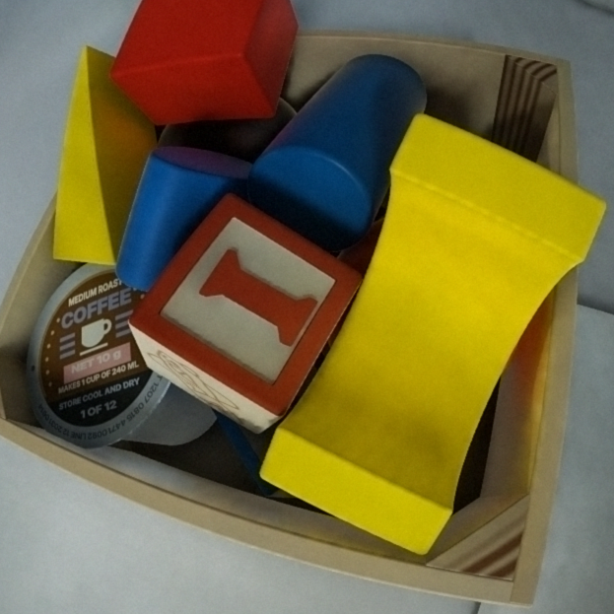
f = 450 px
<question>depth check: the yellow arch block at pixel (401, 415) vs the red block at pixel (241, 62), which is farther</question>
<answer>the red block</answer>
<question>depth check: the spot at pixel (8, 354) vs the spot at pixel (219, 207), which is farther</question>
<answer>the spot at pixel (8, 354)</answer>
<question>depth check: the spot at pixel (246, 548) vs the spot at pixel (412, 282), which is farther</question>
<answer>the spot at pixel (246, 548)</answer>
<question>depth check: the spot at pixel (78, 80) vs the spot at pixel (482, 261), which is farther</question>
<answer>the spot at pixel (78, 80)</answer>
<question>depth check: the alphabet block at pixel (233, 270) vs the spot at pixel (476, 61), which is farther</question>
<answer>the spot at pixel (476, 61)</answer>
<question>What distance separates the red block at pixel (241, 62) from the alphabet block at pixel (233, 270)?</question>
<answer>2.1 inches</answer>
